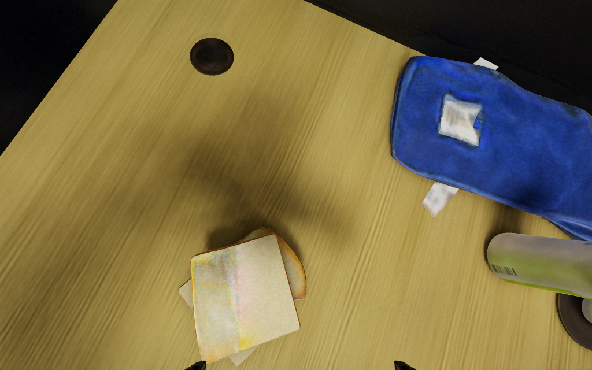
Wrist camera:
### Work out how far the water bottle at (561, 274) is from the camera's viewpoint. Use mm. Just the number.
205

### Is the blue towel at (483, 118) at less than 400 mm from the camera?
yes

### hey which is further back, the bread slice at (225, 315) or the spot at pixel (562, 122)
spot at pixel (562, 122)

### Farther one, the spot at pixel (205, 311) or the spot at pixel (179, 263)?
spot at pixel (179, 263)

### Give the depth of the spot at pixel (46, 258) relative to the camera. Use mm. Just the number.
227

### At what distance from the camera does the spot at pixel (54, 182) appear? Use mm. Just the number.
241

